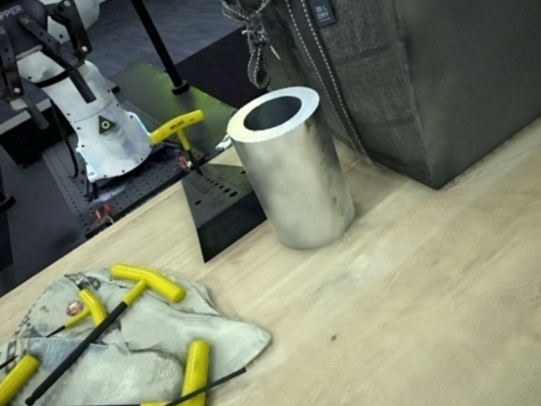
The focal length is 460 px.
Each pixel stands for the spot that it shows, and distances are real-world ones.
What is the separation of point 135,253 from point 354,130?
13.28 inches

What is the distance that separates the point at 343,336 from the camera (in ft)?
1.389

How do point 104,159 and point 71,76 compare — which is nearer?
point 71,76

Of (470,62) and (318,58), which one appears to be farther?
(318,58)

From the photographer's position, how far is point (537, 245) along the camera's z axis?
0.426 meters

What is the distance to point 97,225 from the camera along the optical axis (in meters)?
0.948

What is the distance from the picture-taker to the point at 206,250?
56.4 centimetres

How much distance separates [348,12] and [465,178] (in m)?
0.228

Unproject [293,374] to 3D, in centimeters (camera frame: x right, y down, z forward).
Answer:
(2.0, 15.3, 41.2)

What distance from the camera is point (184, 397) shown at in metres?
0.404

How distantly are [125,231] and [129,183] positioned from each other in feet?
1.219

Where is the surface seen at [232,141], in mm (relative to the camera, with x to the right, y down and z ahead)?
(-38, -62, 466)

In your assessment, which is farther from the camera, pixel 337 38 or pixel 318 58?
pixel 318 58

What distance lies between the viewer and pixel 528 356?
35.4 centimetres

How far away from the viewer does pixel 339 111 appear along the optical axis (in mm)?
552

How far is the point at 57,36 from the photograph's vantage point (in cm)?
88.2

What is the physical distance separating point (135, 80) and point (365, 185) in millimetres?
1298
